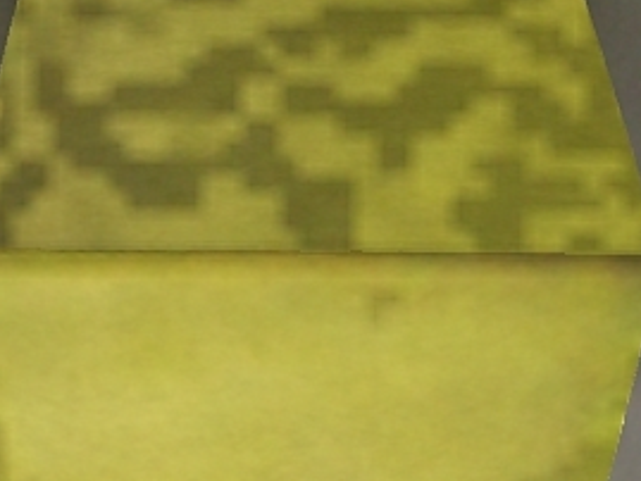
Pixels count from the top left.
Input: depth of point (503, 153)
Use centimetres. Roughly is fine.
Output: around 12 cm
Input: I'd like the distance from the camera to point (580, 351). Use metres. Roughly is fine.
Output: around 0.12 m
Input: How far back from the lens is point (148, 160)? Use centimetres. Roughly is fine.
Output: around 12 cm
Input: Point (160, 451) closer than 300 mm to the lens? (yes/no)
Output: yes
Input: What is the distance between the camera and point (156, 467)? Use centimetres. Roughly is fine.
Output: around 13 cm
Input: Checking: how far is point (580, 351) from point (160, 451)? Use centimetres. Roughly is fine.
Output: around 4 cm
